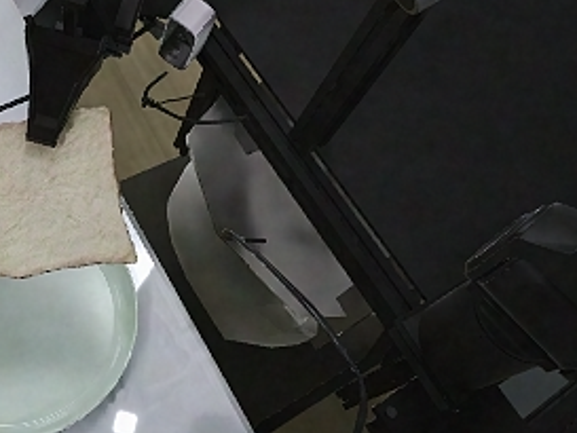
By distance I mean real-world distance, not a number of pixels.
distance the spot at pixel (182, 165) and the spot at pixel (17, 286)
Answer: 0.824m.
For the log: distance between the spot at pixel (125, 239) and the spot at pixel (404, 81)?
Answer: 0.482m.
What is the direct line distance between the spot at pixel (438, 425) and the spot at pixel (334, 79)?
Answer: 0.309m.
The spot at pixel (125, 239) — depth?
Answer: 0.439m.
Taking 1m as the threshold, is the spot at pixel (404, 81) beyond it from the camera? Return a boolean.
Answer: False
